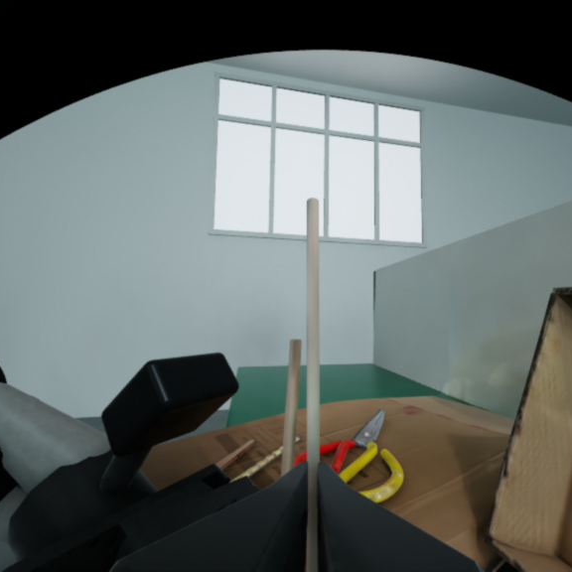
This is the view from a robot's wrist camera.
The planar move that aligns the end effector with the long wooden stick at pixel (290, 421) is 0.4 in to the left and 0.5 in up.
The approach depth from the fingertips to the scissors at pixel (368, 428) is about 12.7 in.
Relative to the gripper, the scissors at pixel (368, 428) is on the right.
The axial distance from the jaws to the long wooden stick at pixel (290, 421) is 0.7 in.
